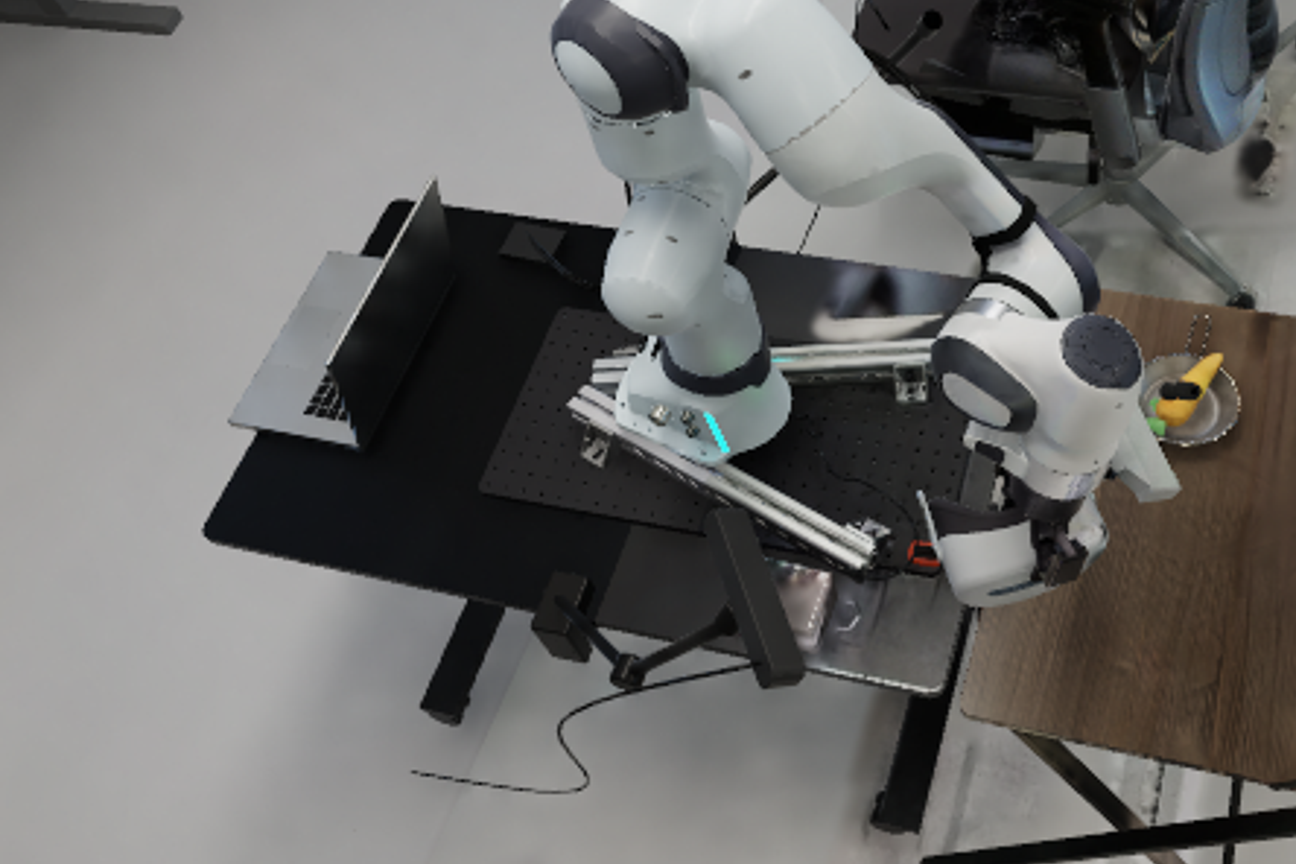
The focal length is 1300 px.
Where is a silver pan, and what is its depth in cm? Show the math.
Pixel: (1218, 395)
Edges: (1175, 443), (1237, 387)
Size in the image = sqrt((1237 - 1175)^2 + (443 - 387)^2) = 84 px
Physical size ≈ 10.5 cm
Depth = focal length * physical size / size in the image = 1300 * 10.5 / 84 = 162.5 cm
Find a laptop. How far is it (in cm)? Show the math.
Pixel: (357, 357)
Edges: (294, 437), (440, 192)
Size in the image = sqrt((440 - 294)^2 + (437 - 192)^2) = 285 px
Physical size ≈ 38.5 cm
Depth = focal length * physical size / size in the image = 1300 * 38.5 / 285 = 175.6 cm
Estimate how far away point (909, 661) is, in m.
1.503
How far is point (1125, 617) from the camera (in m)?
1.508
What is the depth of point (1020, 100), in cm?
224.2
